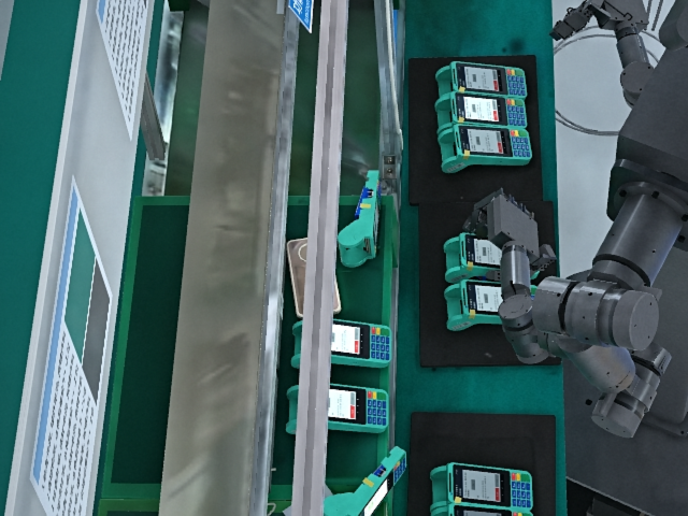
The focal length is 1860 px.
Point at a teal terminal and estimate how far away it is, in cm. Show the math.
Location: (371, 347)
Endpoints: (359, 365), (363, 322)
Span in pixels = sqrt((363 - 359)^2 + (365 - 322)^2) = 43 px
Physical span ≈ 7.9 cm
Distance from the camera = focal length * physical span / span in pixels = 1860 * 7.9 / 43 = 341.7 cm
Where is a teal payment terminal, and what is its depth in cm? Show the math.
Location: (486, 297)
Endpoints: (472, 279), (475, 323)
Span in pixels = sqrt((475 - 472)^2 + (323 - 279)^2) = 44 px
Physical span ≈ 8.1 cm
Distance from the camera = focal length * physical span / span in pixels = 1860 * 8.1 / 44 = 342.4 cm
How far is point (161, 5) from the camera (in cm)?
384.9
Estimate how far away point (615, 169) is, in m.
2.777
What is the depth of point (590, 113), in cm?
451.1
